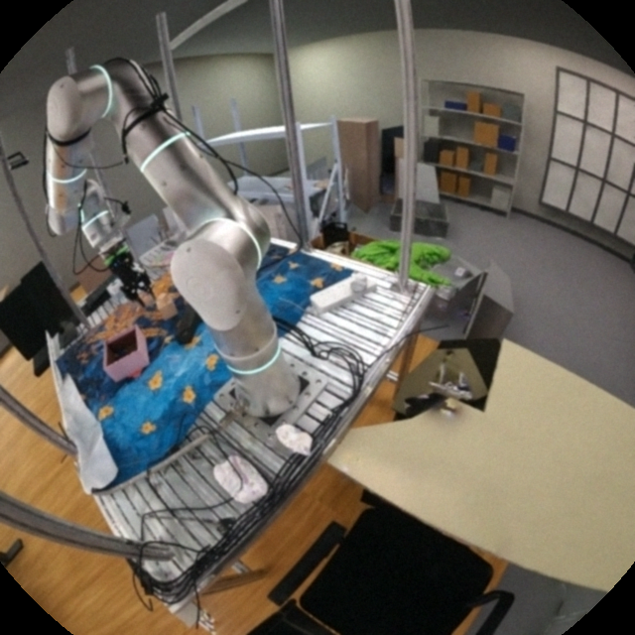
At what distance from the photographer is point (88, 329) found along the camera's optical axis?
96.7 cm

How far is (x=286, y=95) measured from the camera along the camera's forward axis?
2.409ft

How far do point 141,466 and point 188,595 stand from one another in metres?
0.34

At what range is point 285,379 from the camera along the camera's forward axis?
1.955 feet

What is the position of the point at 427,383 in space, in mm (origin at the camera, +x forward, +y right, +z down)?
(750, 321, 193)

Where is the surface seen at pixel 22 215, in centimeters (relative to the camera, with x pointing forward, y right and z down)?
(55.1, -110.7, -38.1)

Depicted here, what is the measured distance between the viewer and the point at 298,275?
104.1 centimetres

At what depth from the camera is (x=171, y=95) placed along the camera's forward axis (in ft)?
2.65

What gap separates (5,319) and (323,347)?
206.6 centimetres

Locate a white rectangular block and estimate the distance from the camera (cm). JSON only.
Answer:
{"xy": [358, 289], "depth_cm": 87.7}

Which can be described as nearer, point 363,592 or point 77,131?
point 77,131

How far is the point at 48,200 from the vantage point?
14.96 inches

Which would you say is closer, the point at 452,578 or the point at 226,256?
the point at 226,256

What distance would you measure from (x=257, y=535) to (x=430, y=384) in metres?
0.60

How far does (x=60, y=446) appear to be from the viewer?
0.48 meters

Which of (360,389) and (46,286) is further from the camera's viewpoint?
(46,286)

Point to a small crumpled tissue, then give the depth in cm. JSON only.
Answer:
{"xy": [284, 433], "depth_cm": 56.3}

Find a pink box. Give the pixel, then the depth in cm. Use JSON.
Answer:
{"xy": [129, 358], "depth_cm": 72.0}

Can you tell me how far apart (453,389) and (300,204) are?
0.86 metres

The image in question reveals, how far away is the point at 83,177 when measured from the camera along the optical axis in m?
0.39
